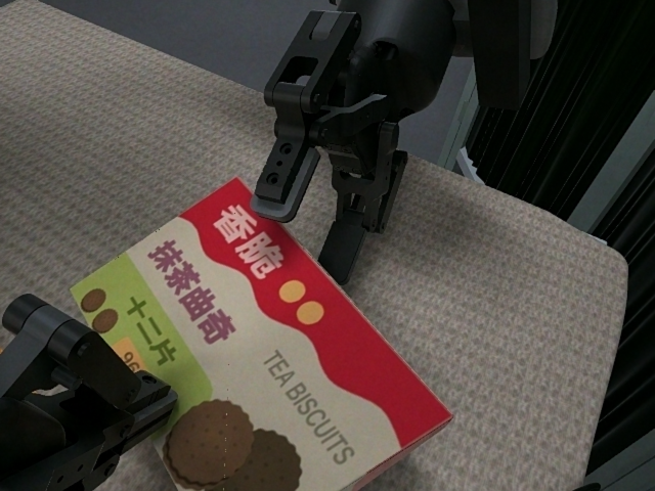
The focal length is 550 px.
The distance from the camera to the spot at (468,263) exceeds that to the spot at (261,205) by 14.7 cm.
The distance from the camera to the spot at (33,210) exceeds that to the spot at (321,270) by 12.5 cm.
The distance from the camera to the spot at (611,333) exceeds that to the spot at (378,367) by 14.2 cm.
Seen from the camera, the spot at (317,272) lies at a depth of 26.1 cm.
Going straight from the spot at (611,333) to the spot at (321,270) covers 23.4 cm.
